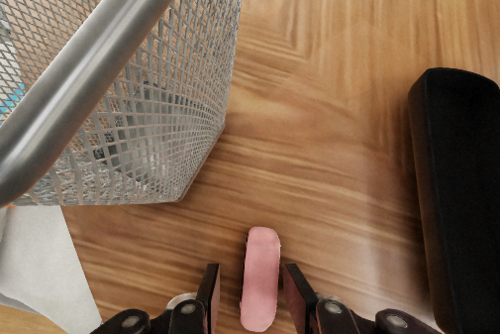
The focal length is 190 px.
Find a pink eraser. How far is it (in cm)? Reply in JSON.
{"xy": [264, 277], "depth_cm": 11.2}
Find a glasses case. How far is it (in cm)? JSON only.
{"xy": [482, 218], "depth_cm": 12.4}
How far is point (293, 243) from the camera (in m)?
0.125
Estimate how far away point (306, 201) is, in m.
0.130
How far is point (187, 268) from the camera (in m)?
0.123
